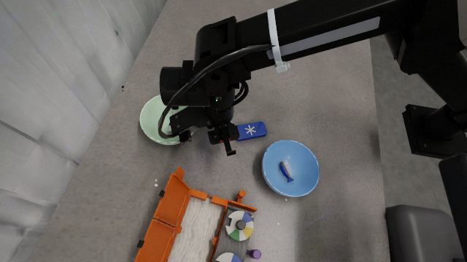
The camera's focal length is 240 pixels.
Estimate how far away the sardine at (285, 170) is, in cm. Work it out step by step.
Real size ≈ 5.0 cm
Edge pixels: (281, 161), (290, 181)
Size in the image = sqrt((290 - 281)^2 + (181 - 161)^2) = 22 px
Depth = focal length * real size / size in the image = 240 * 5.0 / 22 = 54.5 cm
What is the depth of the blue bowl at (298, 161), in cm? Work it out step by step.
Real size ≈ 13.2 cm
Edge pixels: (290, 139), (290, 197)
Size in the image = 197 - 139 = 58 px
Depth = focal length * real size / size in the image = 240 * 13.2 / 58 = 54.6 cm
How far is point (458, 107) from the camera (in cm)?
40.0
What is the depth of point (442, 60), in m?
0.28
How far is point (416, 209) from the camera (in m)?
0.52
